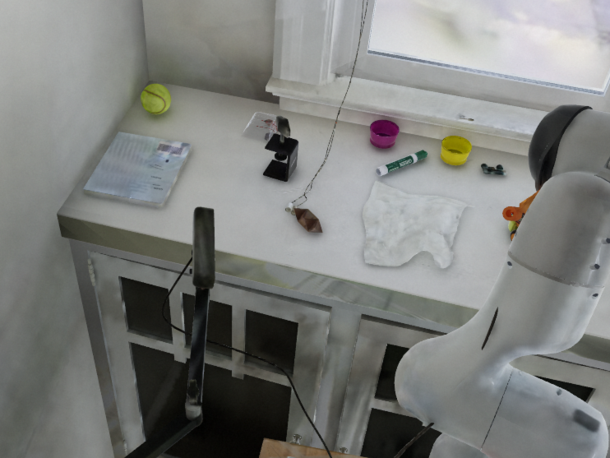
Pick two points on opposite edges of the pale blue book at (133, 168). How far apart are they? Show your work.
Real span ≈ 15.9 cm
Endpoints: (99, 162), (178, 176)
Apparent span = √((178 − 99)² + (176 − 162)²) = 80 px
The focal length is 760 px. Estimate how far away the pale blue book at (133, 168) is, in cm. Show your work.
Depth = focal length × real span ÷ apparent span = 760 × 15.9 ÷ 80 = 151.1 cm
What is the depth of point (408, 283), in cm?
128.6
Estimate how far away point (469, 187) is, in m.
1.47
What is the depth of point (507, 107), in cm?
153.1
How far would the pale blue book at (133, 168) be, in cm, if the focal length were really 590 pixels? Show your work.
Depth = focal length × real span ÷ apparent span = 590 × 15.9 ÷ 80 = 117.3 cm
